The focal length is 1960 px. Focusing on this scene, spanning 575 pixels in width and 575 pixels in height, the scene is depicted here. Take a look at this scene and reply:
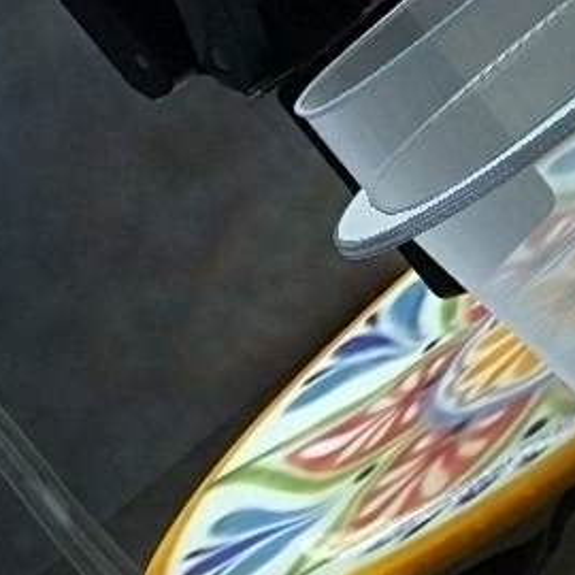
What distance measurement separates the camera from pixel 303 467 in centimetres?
49.9

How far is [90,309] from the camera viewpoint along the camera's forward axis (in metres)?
0.59

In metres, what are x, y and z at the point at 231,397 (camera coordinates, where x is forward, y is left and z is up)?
(0.597, 0.017, -0.033)

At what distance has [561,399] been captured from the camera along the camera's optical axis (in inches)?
15.75

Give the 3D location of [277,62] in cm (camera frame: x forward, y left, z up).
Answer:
(26.1, 0.1, 3.0)

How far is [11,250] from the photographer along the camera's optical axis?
593 mm

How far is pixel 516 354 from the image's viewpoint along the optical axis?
455 mm

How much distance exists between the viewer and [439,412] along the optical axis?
1.511ft

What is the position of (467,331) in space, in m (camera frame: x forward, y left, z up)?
(0.510, -0.047, -0.011)

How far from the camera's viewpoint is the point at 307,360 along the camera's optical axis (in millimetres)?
596

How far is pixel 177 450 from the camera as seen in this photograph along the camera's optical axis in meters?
0.60

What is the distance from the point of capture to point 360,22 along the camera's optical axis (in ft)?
0.86
